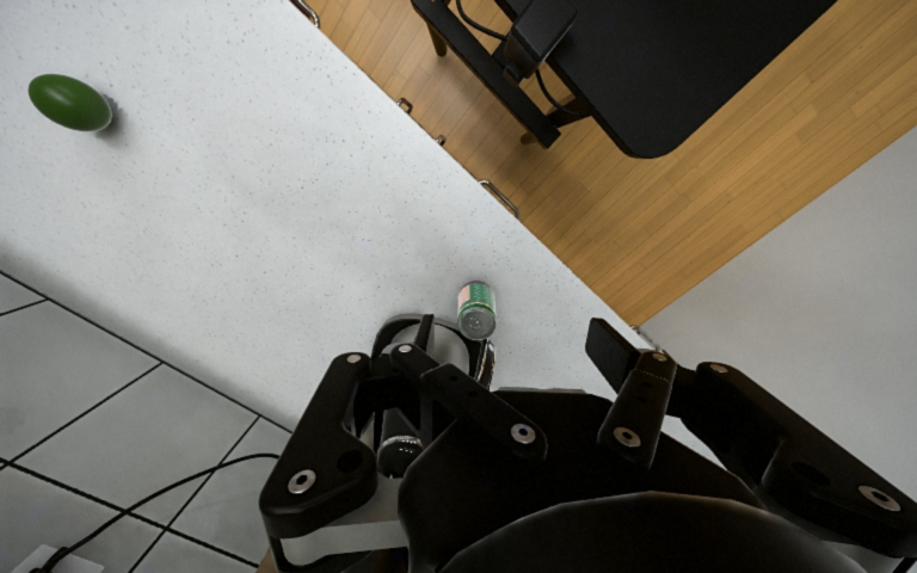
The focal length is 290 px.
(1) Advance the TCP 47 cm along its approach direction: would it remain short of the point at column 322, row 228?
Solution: No
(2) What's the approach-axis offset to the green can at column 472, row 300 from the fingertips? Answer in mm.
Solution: ~208 mm
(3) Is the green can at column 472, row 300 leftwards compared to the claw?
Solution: Yes
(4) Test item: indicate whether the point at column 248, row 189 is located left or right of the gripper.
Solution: Left
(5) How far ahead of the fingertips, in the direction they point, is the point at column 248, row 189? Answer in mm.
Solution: ~276 mm
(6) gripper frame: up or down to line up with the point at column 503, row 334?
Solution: Down
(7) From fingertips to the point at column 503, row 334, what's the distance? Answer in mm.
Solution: ~333 mm
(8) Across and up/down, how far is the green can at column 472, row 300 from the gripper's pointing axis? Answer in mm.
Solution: Left: 13 mm, down: 69 mm
